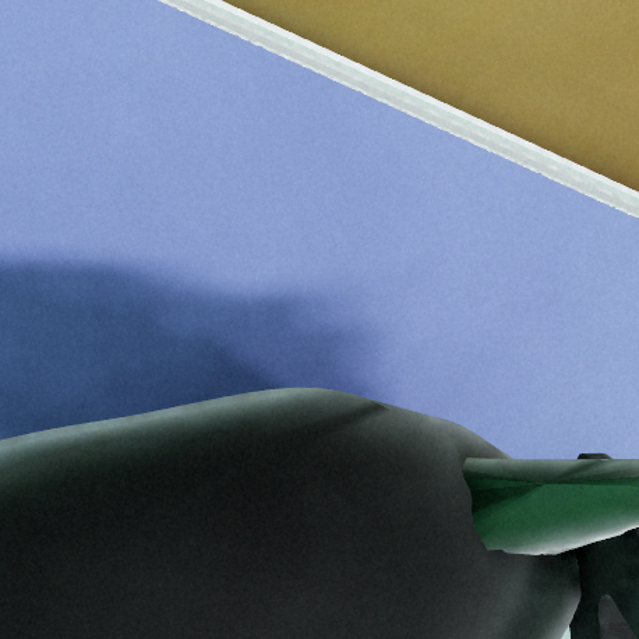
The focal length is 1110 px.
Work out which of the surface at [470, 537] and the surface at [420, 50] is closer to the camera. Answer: surface at [470, 537]
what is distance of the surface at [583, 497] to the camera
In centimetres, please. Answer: 10.6
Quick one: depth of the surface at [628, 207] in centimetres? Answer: 16.7
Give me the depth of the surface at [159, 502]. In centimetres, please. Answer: 9.0
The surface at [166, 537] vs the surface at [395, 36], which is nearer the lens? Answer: surface at [166, 537]
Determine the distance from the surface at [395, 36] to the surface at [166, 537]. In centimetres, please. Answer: 8.6
